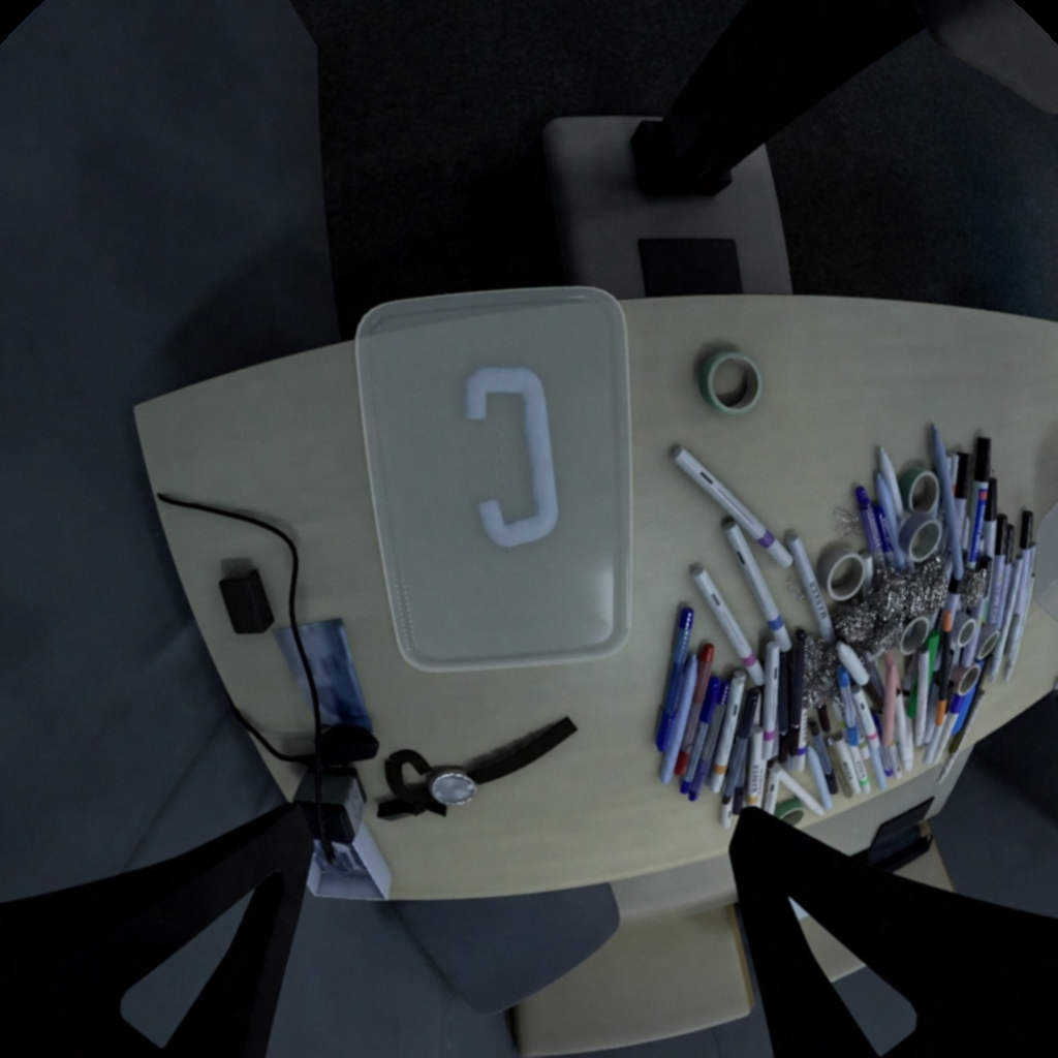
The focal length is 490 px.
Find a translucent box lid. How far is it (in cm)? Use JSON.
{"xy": [547, 418], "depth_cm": 32.0}
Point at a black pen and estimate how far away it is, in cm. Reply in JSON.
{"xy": [799, 665], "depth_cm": 36.9}
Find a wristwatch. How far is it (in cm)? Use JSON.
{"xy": [444, 785], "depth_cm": 40.4}
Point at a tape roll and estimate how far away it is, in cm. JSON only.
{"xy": [856, 563], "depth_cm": 36.5}
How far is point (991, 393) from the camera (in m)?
0.33
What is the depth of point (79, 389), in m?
0.27
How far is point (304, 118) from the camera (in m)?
0.73
